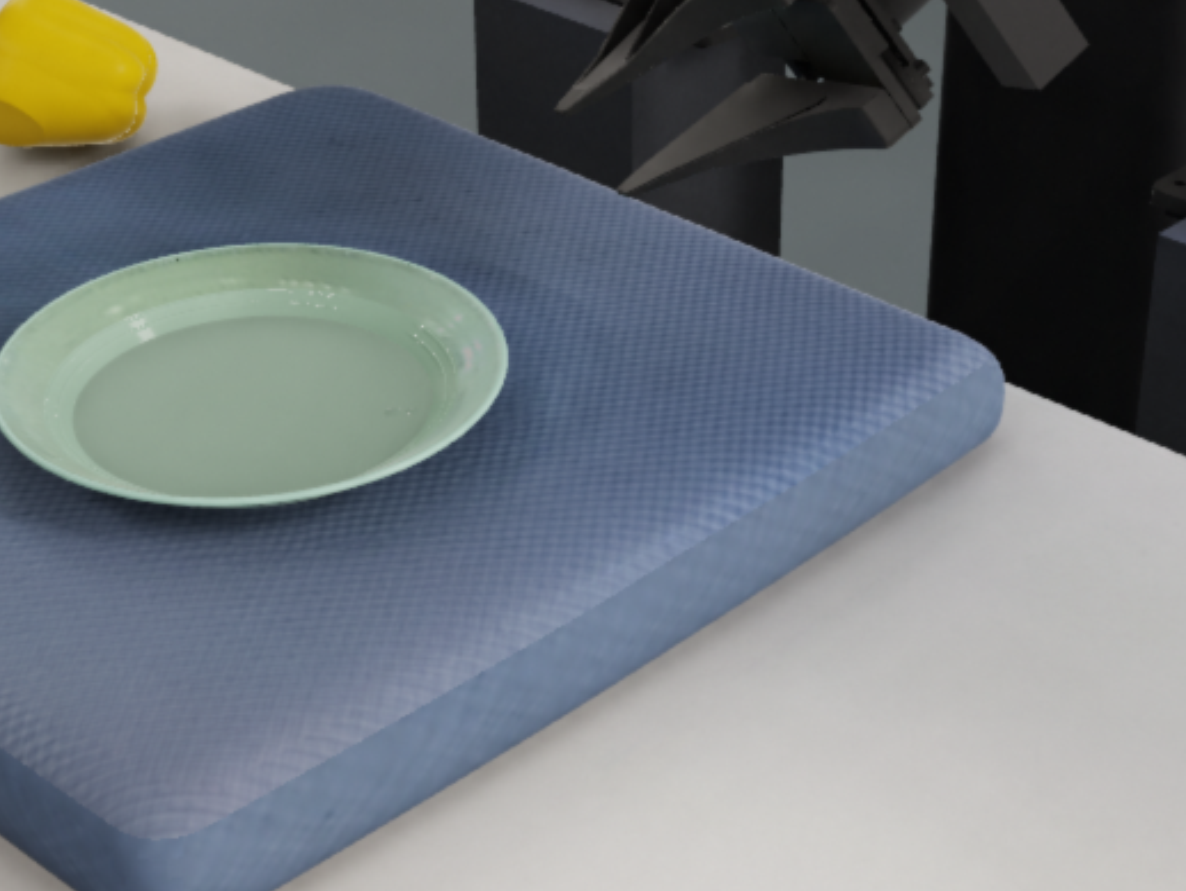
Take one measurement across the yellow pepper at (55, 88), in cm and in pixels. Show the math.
Physical span: about 8.2 cm
Edges: (27, 146), (96, 9)
Span in the image = sqrt((96 - 27)^2 + (146 - 9)^2) = 153 px
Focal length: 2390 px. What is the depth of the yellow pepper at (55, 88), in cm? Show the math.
Depth = focal length * physical span / span in the image = 2390 * 8.2 / 153 = 128.1 cm
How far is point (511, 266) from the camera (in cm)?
104.4
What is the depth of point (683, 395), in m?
0.943
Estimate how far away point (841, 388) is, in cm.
94.7
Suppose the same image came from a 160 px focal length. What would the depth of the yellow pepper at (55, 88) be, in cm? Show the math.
Depth = focal length * physical span / span in the image = 160 * 8.2 / 153 = 8.6 cm
